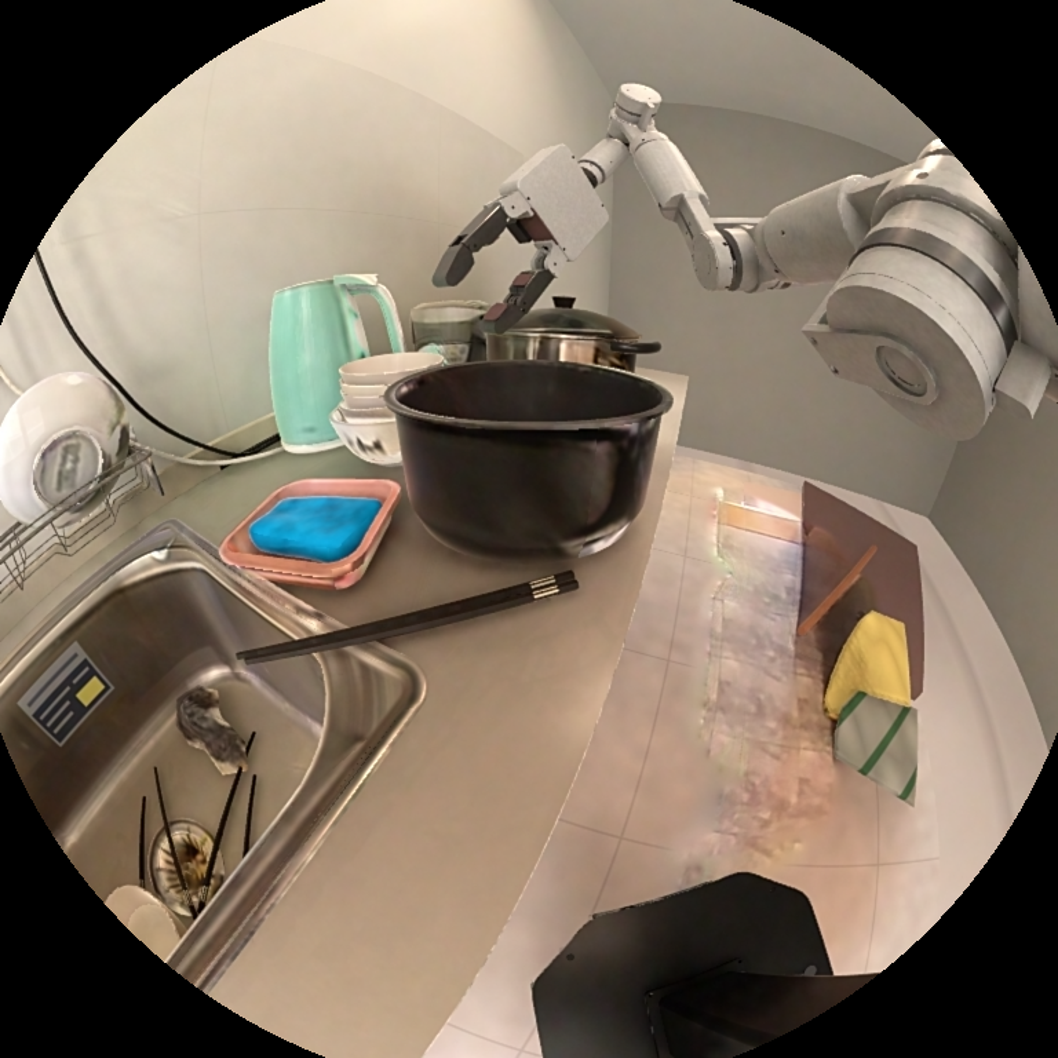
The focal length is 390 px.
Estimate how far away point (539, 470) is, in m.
0.232
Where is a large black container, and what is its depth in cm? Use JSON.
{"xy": [553, 433], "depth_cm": 21.9}
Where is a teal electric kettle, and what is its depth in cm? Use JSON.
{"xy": [299, 357], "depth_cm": 41.3}
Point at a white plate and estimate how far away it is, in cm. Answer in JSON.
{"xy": [98, 437], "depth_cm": 21.1}
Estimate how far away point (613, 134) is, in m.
0.389
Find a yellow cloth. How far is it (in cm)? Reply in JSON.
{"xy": [867, 671], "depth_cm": 80.4}
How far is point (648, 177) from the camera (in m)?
0.367
